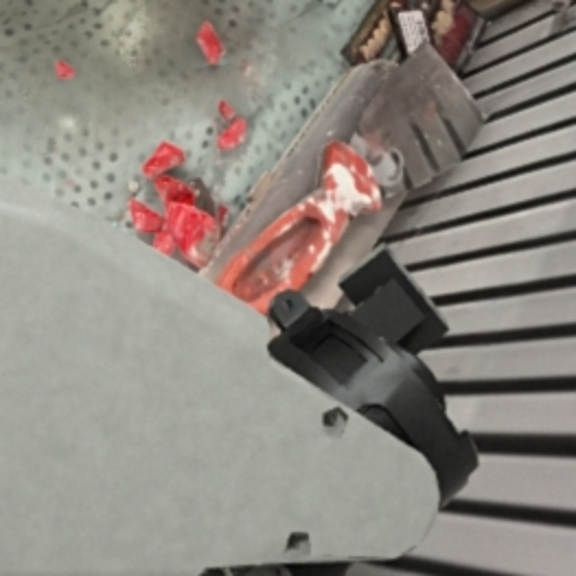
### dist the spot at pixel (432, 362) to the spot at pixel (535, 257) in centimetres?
~6.7 cm

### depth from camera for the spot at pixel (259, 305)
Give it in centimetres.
~53.9 cm

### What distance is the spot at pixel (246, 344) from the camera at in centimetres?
~24.8 cm

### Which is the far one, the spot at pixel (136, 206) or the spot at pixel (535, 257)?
The spot at pixel (136, 206)

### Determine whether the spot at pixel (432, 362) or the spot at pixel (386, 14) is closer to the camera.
The spot at pixel (432, 362)

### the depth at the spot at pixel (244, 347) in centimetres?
~24.7 cm

